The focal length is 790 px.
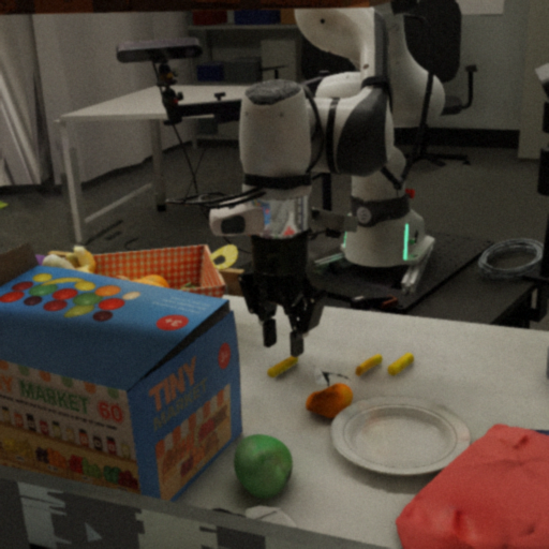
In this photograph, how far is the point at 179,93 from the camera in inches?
65.58

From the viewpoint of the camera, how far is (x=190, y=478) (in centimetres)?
84.7

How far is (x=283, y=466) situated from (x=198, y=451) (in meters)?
0.097

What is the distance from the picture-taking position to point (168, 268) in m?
1.271

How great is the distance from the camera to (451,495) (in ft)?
2.580

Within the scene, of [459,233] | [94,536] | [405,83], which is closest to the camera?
[94,536]

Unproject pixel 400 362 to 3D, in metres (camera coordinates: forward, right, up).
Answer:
(1.060, 0.170, -0.119)

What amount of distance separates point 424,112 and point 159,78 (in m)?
0.568

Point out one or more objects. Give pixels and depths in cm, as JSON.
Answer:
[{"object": "orange toy", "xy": [341, 392], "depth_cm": 95.2}, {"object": "green toy", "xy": [254, 453], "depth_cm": 81.5}, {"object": "white plate", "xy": [432, 439], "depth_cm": 91.0}, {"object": "yellow fry", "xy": [294, 360], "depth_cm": 108.8}]

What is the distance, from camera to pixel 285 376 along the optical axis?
106.5 cm

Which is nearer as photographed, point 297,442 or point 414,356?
point 297,442

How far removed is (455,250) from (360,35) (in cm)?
84.7

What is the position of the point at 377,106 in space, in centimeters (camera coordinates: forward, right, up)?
(98.7, 13.0, 21.1)

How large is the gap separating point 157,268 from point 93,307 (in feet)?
1.314

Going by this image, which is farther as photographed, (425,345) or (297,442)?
(425,345)

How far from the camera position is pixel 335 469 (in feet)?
2.851

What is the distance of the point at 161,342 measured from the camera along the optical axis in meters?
0.788

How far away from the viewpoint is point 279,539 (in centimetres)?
65.3
